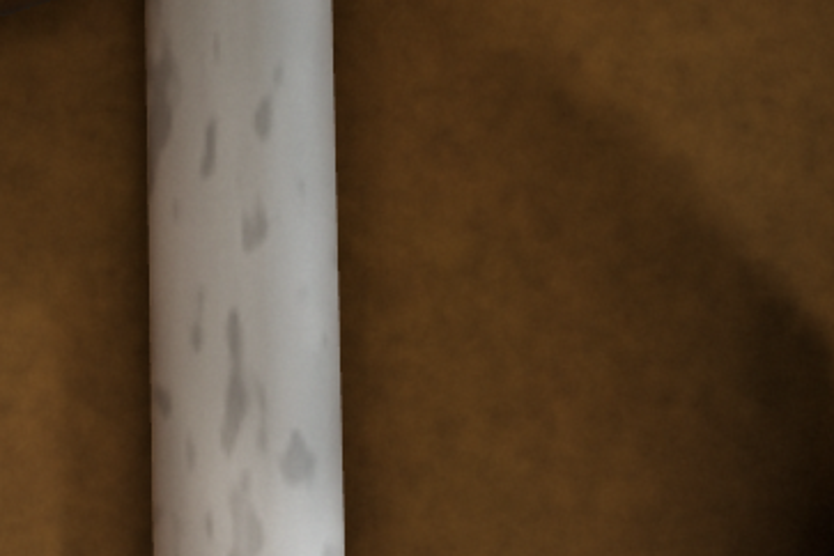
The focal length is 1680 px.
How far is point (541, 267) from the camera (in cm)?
16.3
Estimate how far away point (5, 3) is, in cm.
16.1
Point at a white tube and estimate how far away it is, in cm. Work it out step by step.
Location: (219, 19)
Edge pixels: (151, 460), (342, 458)
Apparent size = sqrt((342 - 151)^2 + (460 - 458)^2) = 191 px
True size: about 1.7 cm
Depth = focal length * true size / apparent size = 1680 * 1.7 / 191 = 15.0 cm
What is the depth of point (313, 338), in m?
0.150
